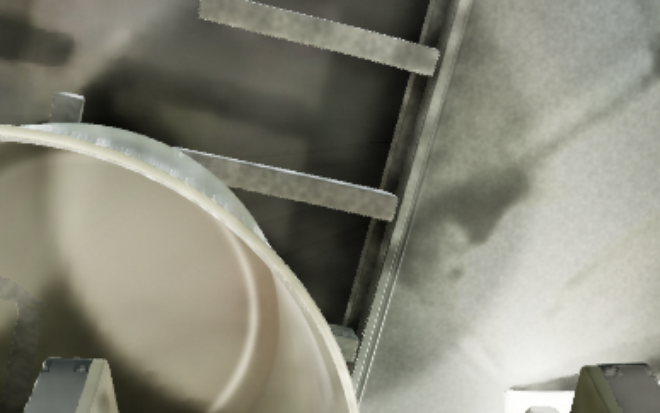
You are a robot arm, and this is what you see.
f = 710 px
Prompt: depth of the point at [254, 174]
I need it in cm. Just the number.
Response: 27

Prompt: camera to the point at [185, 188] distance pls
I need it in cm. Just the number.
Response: 15

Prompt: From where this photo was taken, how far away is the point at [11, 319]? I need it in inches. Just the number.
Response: 10

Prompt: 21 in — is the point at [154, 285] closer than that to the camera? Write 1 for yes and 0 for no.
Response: 1

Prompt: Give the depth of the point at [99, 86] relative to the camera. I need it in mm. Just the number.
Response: 305

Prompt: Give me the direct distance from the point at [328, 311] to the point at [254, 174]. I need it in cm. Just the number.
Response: 10

